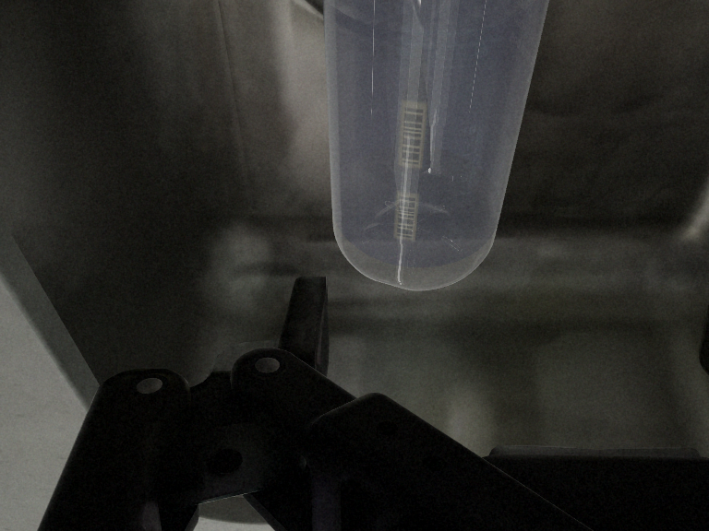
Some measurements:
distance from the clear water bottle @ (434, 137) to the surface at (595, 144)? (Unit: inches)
5.1 inches.
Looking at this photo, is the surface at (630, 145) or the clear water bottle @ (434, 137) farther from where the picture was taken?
The surface at (630, 145).
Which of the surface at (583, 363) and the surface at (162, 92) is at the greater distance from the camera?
The surface at (583, 363).
